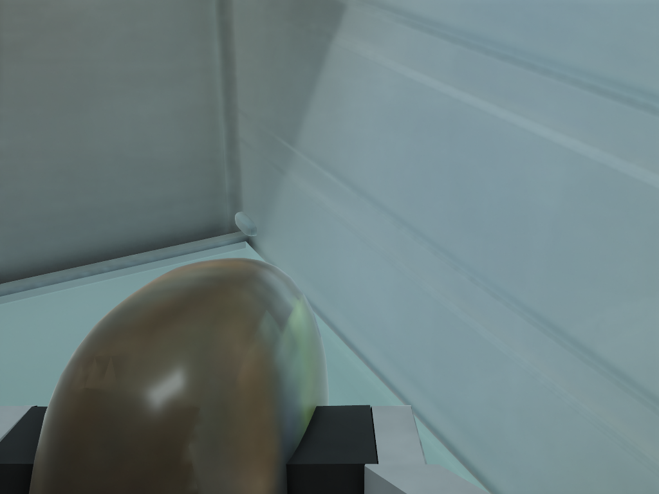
Give me the depth of the point at (380, 480).
Options: 7.5 cm | 13.8 cm | 25.5 cm
7.5 cm
How distant is the point at (252, 397) from the point at (302, 397)? I need it in centimetres.
1.2 cm
Give me the depth of the point at (252, 397).
Options: 2.0 cm | 4.8 cm | 7.4 cm | 3.1 cm
7.4 cm
What is the distance between the camera and the point at (197, 409)?
Options: 3.6 cm | 1.9 cm | 7.0 cm
7.0 cm
Say whether the point at (75, 433) sits closer to the lens than the point at (325, 391) does.
Options: No | Yes
Yes
